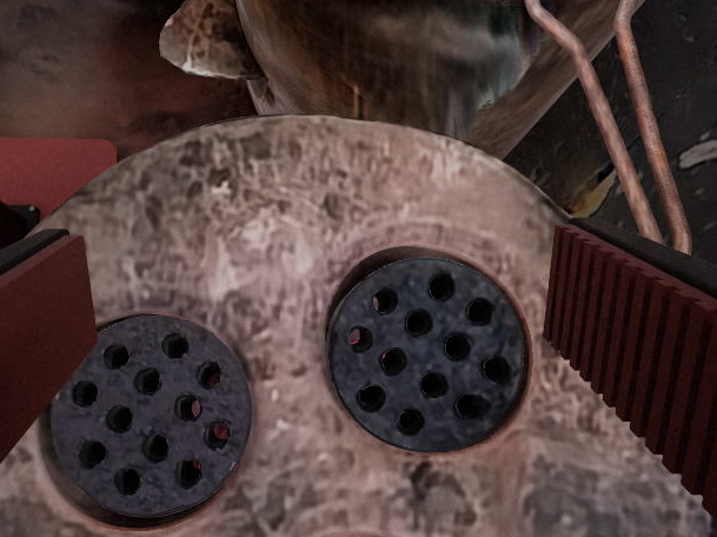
- How far should the jaws open to grab the black briquette at (x=475, y=353)?
- The black briquette at (x=475, y=353): about 10 cm.
- How far from the camera would you say the black briquette at (x=475, y=353) is?
- It's 32 cm away.
